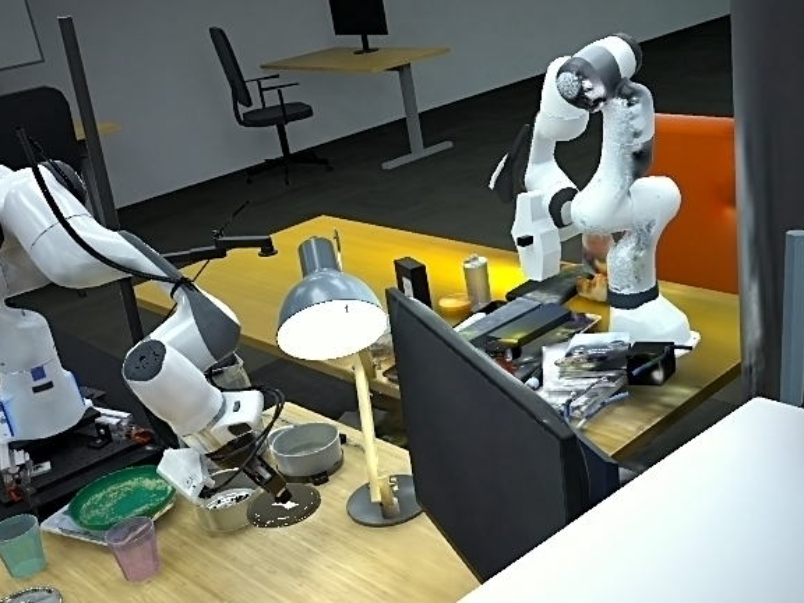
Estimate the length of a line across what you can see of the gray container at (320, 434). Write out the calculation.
Actual span ≈ 11.9 cm
Edge pixels: (276, 461), (341, 448)
Span in the image = √((341 - 276)² + (461 - 448)²) = 66 px
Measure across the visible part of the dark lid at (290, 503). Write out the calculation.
Actual span ≈ 11.9 cm
Edge pixels: (247, 518), (319, 494)
Span in the image = √((319 - 247)² + (518 - 494)²) = 76 px
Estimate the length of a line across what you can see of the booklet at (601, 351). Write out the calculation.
Actual span ≈ 14.2 cm
Edge pixels: (565, 353), (627, 350)
Span in the image = √((627 - 565)² + (353 - 350)²) = 62 px
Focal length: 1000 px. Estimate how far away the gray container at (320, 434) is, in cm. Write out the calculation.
Distance = focal length · actual span / span in the image = 1000 · 11.9 / 66 = 180.3 cm
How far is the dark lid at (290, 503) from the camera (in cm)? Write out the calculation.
Distance = focal length · actual span / span in the image = 1000 · 11.9 / 76 = 156.6 cm
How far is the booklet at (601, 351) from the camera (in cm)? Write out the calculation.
Distance = focal length · actual span / span in the image = 1000 · 14.2 / 62 = 229.0 cm
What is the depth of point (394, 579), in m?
1.524
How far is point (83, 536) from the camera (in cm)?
171.0
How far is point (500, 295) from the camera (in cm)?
277.1
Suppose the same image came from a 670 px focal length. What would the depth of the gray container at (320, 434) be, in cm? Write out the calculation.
Distance = focal length · actual span / span in the image = 670 · 11.9 / 66 = 120.8 cm
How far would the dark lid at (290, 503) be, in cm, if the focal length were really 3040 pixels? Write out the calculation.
Distance = focal length · actual span / span in the image = 3040 · 11.9 / 76 = 476.0 cm
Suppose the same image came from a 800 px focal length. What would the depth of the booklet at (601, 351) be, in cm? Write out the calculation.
Distance = focal length · actual span / span in the image = 800 · 14.2 / 62 = 183.2 cm
